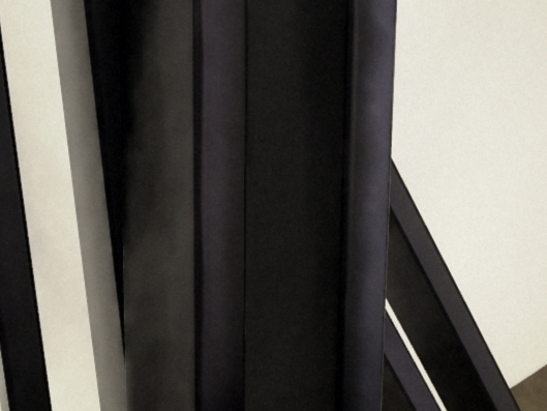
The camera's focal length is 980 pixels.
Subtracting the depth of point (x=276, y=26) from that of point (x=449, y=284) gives 6.1 centimeters.
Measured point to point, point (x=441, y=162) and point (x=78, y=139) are 27.6 centimeters apart.
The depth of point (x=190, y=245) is 7.9 centimeters.
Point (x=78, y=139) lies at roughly 11.2 centimeters from the camera.
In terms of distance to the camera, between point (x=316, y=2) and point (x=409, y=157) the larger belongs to point (x=409, y=157).
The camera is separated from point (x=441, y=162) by 37.4 centimeters.
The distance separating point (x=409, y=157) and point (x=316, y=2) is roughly 29.0 centimeters.
